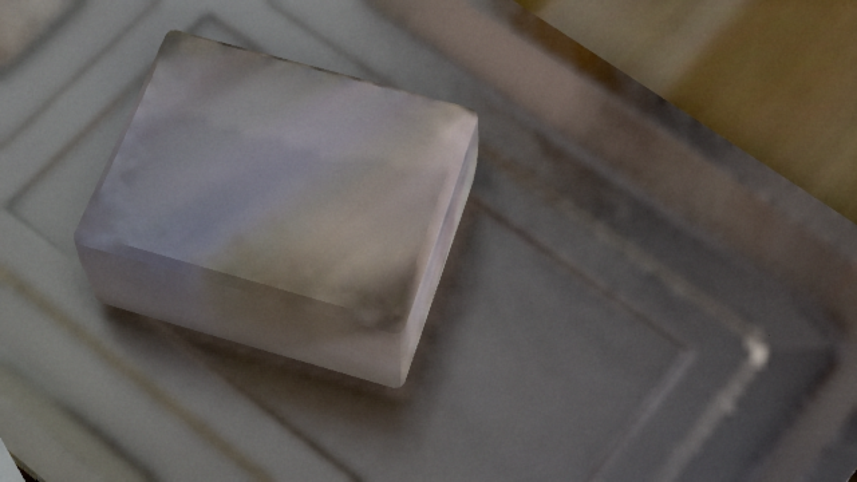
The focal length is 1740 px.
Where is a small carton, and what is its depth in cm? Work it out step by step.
Position in the image: (241, 192)
Edges: (111, 154), (448, 252)
Size in the image = √((448 − 111)² + (252 − 154)²) = 351 px
True size ≈ 9.9 cm
Distance from the camera = focal length × true size / size in the image = 1740 × 9.9 / 351 = 49.1 cm
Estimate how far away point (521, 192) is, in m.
0.537
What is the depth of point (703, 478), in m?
0.496
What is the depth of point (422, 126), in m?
0.498
